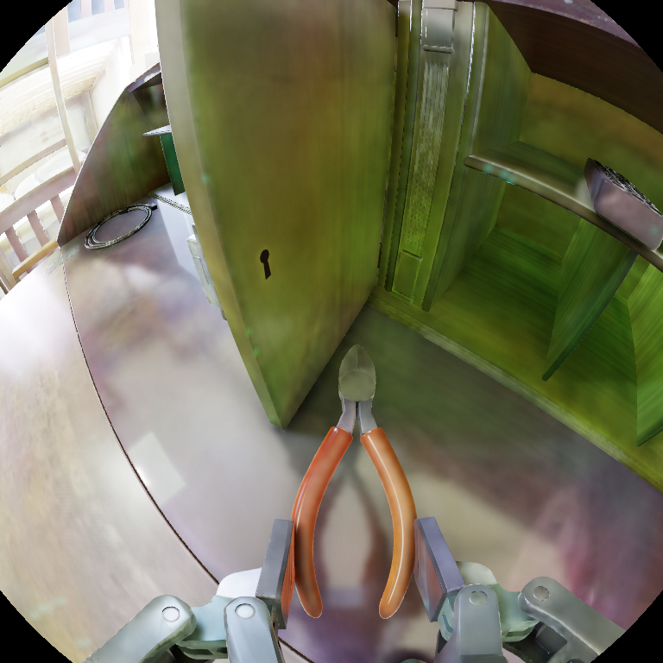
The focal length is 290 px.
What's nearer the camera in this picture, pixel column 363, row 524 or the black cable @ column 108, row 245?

pixel column 363, row 524

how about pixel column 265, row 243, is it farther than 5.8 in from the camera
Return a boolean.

false

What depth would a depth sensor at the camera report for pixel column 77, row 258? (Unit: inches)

Pixel column 77, row 258 sits about 13.2 in away.

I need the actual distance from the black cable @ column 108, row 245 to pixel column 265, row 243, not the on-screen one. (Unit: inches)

I'd say 16.6 in.

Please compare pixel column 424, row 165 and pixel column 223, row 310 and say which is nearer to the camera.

Pixel column 223, row 310, by the look of it.

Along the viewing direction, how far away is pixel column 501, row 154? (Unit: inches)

The camera is 6.1 in from pixel column 501, row 154.

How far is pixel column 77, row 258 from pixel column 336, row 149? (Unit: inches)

My estimate is 18.9 in.

